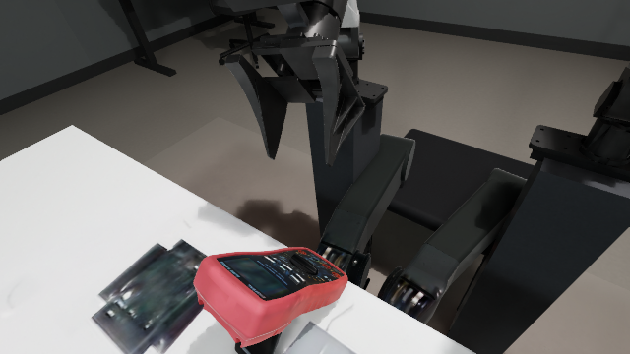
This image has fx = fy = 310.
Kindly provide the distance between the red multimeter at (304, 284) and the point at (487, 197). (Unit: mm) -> 625
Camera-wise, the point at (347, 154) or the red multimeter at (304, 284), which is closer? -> red multimeter at (304, 284)
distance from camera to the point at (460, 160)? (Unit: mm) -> 1038
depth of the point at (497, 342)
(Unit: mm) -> 872
